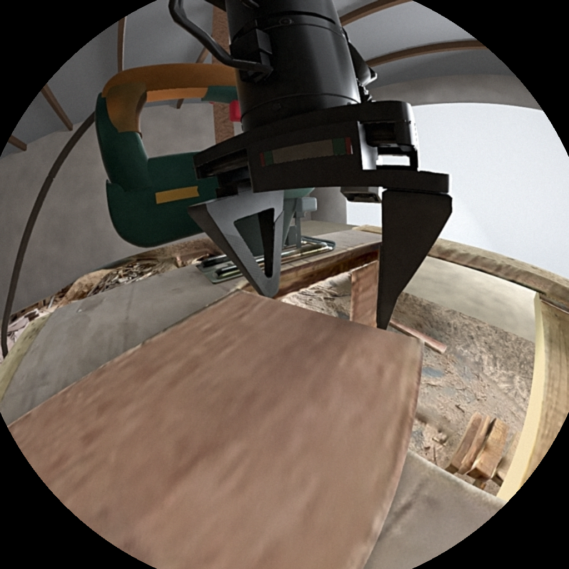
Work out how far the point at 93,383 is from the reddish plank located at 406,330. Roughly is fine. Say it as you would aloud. One hundred thirty-seven centimetres
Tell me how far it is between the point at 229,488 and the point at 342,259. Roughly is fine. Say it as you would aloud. Twenty-three centimetres
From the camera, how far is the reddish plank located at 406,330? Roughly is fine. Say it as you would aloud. One hundred thirteen centimetres
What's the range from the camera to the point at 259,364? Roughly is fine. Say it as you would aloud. Seven centimetres
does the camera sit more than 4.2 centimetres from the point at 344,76 Yes
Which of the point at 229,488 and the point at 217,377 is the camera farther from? The point at 217,377
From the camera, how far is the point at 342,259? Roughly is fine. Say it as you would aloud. Twenty-three centimetres
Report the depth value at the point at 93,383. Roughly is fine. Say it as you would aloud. Six centimetres
